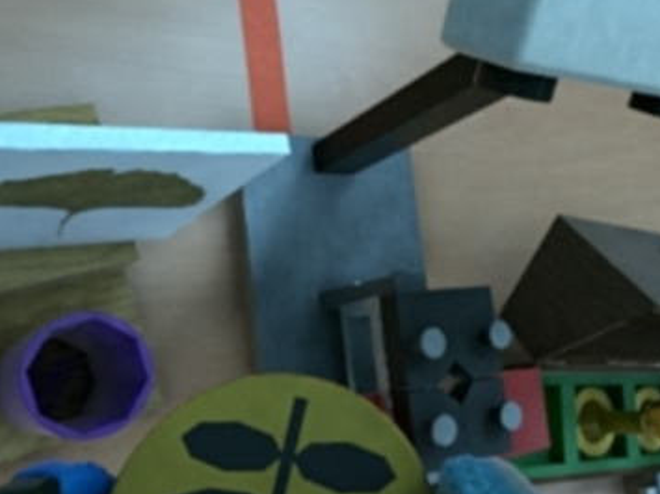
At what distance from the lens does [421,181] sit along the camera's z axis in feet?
1.26

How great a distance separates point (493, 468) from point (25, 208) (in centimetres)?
16.4

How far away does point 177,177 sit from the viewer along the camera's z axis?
197 mm

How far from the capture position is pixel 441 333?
0.833ft

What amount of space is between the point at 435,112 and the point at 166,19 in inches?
5.45

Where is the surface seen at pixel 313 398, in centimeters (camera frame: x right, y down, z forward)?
(-0.2, 1.9, 8.8)

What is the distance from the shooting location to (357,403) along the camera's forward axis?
0.09 metres

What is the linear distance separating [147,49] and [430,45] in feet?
0.54

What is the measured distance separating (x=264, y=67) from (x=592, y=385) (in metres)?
0.26

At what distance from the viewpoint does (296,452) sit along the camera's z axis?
0.09 metres

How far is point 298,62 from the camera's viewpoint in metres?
0.36

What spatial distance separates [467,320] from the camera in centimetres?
27.3

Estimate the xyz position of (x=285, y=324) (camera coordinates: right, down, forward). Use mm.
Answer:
(-19, 34, 313)

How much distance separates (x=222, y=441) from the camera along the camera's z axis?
87 millimetres
